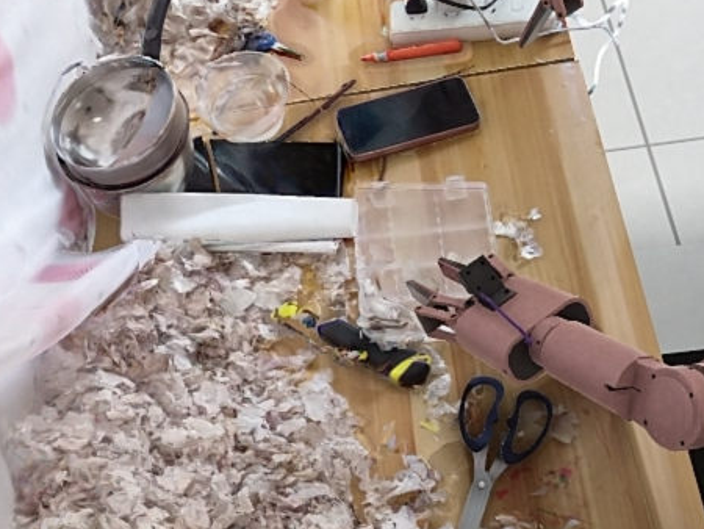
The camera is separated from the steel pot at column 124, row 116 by 0.977 m.
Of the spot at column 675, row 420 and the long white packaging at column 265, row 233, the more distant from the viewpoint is the long white packaging at column 265, row 233.
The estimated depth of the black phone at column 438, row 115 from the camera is 1.029 m.
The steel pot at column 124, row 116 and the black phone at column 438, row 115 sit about 0.359 m from each other.
